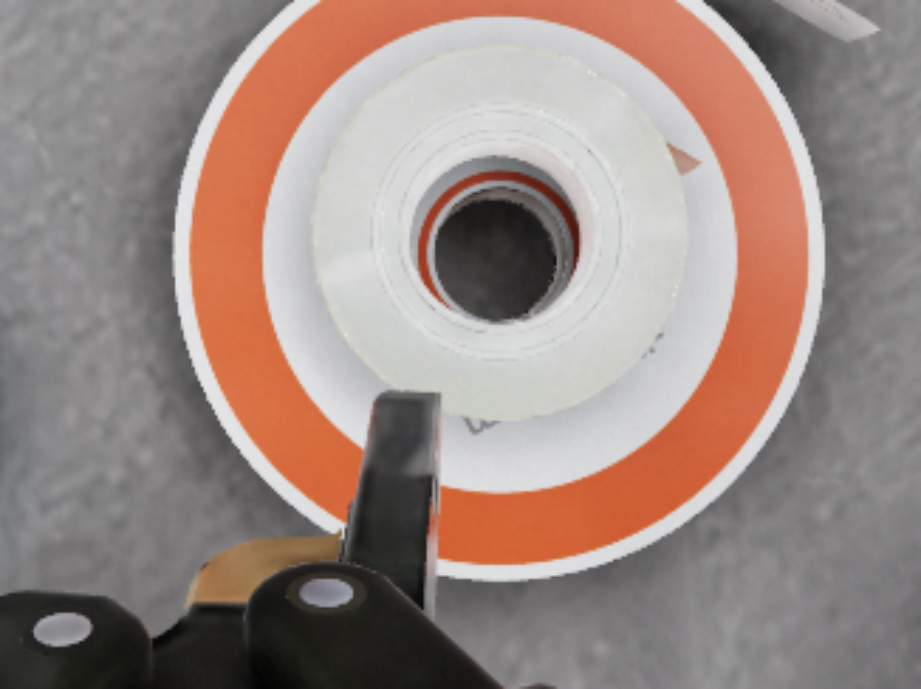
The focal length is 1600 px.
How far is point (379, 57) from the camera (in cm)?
24.5
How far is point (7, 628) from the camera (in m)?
0.112
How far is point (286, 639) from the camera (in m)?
0.112
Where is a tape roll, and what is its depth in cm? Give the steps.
Position in the image: (439, 134)
Edge pixels: (330, 147), (668, 315)
Apparent size = sqrt((668 - 330)**2 + (315 - 147)**2) = 377 px
Real size ~ 5.3 cm
Distance from the camera = focal length * real size / apparent size = 1600 * 5.3 / 377 = 22.5 cm
